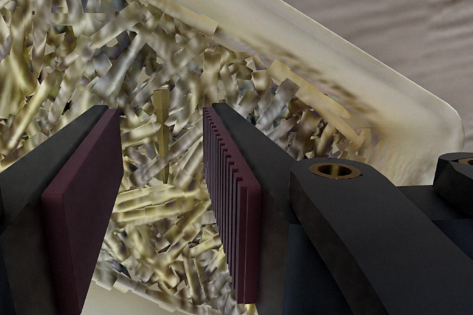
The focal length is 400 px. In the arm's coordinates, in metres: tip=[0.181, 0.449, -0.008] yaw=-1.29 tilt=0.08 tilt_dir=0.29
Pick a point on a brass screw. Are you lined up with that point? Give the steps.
Brass screw: pixel (163, 93)
Where the gripper would land: (162, 136)
Offset right in the picture: about 0.001 m
Offset up in the picture: about 0.013 m
Picture right, in the arm's axes = (cos(yaw), sin(yaw)) = (cos(-1.29), sin(-1.29)) = (0.277, -0.961)
Picture up, in the arm's axes = (-sin(yaw), cos(yaw)) = (0.961, 0.277)
Move = offset right * picture right + offset up * picture up = 0.001 * (0.277, -0.961) + 0.013 * (0.961, 0.277) = (0.013, 0.003) m
Target = tip + move = (0.181, 0.449) + (0.013, 0.003) = (0.194, 0.452) m
Length of the move = sqrt(0.013^2 + 0.003^2) = 0.013 m
Lined up (within 0.02 m)? 0.013 < 0.02, so yes
